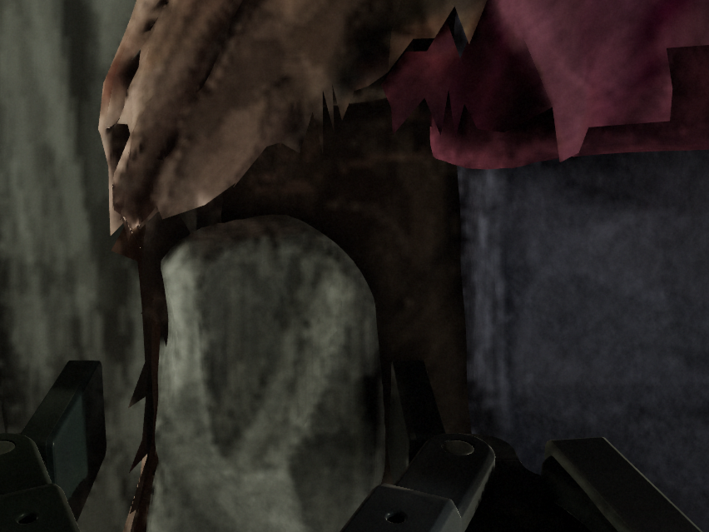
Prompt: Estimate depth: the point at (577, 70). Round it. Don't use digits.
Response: fourteen centimetres

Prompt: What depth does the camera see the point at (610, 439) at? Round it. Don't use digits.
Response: nineteen centimetres

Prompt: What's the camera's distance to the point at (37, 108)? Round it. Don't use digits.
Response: twenty-three centimetres

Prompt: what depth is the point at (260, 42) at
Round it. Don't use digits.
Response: seventeen centimetres

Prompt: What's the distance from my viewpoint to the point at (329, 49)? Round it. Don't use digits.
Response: seventeen centimetres

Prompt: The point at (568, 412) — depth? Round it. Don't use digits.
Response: eighteen centimetres

